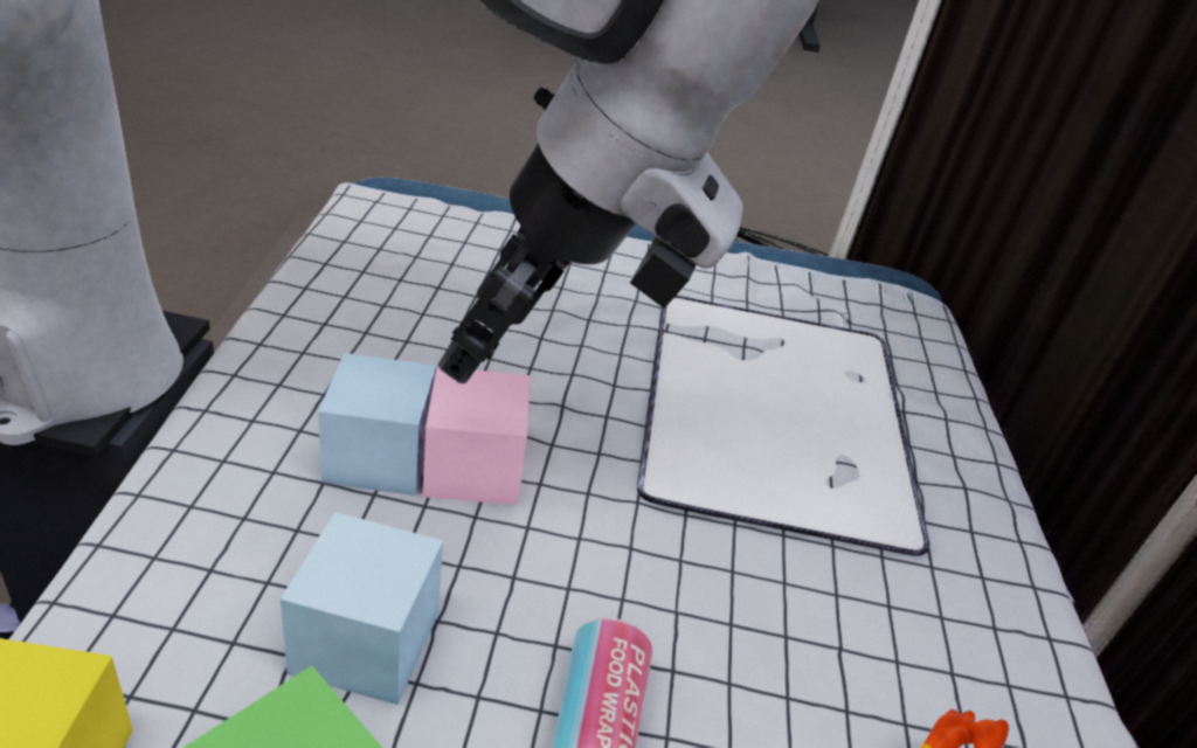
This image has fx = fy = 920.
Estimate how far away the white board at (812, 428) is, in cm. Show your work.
Physical size ≈ 23.1 cm
Edges: (648, 397), (908, 447)
Size in the image = √((908 − 648)² + (447 − 397)²) = 265 px
Distance = focal length × physical size ÷ size in the image = 920 × 23.1 ÷ 265 = 80.2 cm
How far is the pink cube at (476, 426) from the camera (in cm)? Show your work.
Physical size ≈ 9.8 cm
Edges: (470, 501), (481, 370)
Size in the image = √((481 − 470)² + (501 − 370)²) = 131 px
Distance = focal length × physical size ÷ size in the image = 920 × 9.8 ÷ 131 = 68.8 cm
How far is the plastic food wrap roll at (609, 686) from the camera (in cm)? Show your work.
Physical size ≈ 4.7 cm
Edges: (565, 679), (645, 693)
Size in the image = √((645 − 565)² + (693 − 679)²) = 81 px
Distance = focal length × physical size ÷ size in the image = 920 × 4.7 ÷ 81 = 53.4 cm
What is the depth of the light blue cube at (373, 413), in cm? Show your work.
Physical size ≈ 9.7 cm
Edges: (364, 488), (381, 357)
Size in the image = √((381 − 364)² + (488 − 357)²) = 132 px
Distance = focal length × physical size ÷ size in the image = 920 × 9.7 ÷ 132 = 67.6 cm
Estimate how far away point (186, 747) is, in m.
0.44
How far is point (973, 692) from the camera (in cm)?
61.5
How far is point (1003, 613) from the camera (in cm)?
67.5
